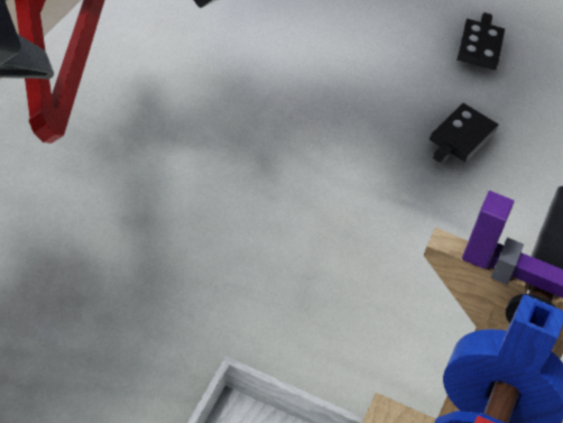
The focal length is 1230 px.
Between the red hanger near (x=45, y=123) and the blue disc near (x=524, y=359), what's the distance (millimeters)? Number only.
261
I'm trying to figure out if the blue disc near (x=524, y=359) or the surface at (x=120, y=220) is closer to the camera. Which?
blue disc near (x=524, y=359)
Estimate the true distance between the surface at (x=395, y=65) and the surface at (x=282, y=82). In millimeters, please. Number only.
89
In this picture, how far from the camera is the red hanger near (x=45, y=123) (millimeters)? Number only.
604
Work out how far the surface at (x=282, y=82) is from the camera's viewpoint. In millimeters, please. Number only.
870
Find the depth of the surface at (x=395, y=65). In millimeters, please. Number only.
898
How much further from the lens than the surface at (x=426, y=320) is the surface at (x=350, y=73) (millimeters)? Number only.
137
From the camera, how far is the surface at (x=55, y=294) (millimeters)? Number only.
726
